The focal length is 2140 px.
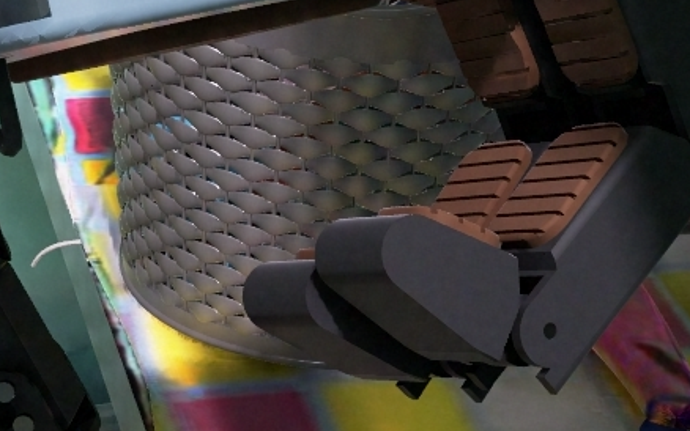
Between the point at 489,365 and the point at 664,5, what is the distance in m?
0.063

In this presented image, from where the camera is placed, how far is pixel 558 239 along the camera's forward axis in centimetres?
32.3

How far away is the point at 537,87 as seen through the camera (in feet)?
1.183

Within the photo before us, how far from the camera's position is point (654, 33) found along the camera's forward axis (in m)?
0.333

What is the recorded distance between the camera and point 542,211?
1.078ft

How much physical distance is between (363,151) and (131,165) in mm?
79

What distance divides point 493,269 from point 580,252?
0.016m

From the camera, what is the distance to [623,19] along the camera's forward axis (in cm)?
33.2

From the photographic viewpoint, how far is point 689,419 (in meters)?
0.593

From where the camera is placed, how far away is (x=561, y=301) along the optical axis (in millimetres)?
322

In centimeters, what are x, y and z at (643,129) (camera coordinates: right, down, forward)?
(4.6, -1.3, 33.2)

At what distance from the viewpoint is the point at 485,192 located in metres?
0.351

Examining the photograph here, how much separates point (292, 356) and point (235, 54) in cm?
9.5

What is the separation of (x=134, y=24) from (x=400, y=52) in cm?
27.8

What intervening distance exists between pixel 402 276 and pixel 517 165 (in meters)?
0.050

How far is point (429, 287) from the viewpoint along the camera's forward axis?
31.1 centimetres

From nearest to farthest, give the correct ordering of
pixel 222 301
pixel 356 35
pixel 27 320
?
pixel 27 320 < pixel 356 35 < pixel 222 301

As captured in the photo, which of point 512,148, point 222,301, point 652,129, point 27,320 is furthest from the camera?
point 222,301

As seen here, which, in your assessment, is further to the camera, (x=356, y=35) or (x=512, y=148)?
(x=356, y=35)

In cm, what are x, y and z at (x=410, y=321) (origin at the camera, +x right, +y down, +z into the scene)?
(1.0, 1.6, 31.9)

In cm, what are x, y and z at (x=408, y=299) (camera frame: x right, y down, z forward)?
(0.9, 1.2, 31.1)

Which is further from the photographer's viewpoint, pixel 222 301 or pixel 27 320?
pixel 222 301

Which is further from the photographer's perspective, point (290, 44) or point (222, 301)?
point (222, 301)
